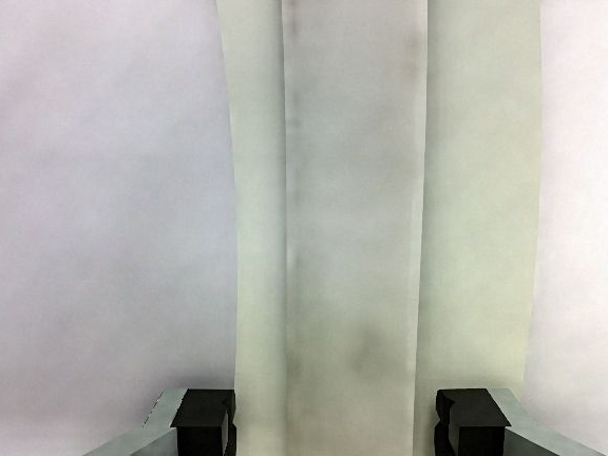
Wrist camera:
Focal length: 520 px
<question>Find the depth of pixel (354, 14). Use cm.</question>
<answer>It's roughly 9.7 cm from the lens.</answer>
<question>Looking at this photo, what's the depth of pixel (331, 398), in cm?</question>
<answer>Its depth is about 11.1 cm.</answer>
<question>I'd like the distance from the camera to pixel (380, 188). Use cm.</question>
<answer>Roughly 10.3 cm.</answer>
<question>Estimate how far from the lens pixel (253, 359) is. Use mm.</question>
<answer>Depth: 115 mm.</answer>
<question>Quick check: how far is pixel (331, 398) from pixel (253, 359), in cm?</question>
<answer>Close to 1.9 cm.</answer>
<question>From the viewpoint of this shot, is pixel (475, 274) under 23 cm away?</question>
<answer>Yes.</answer>
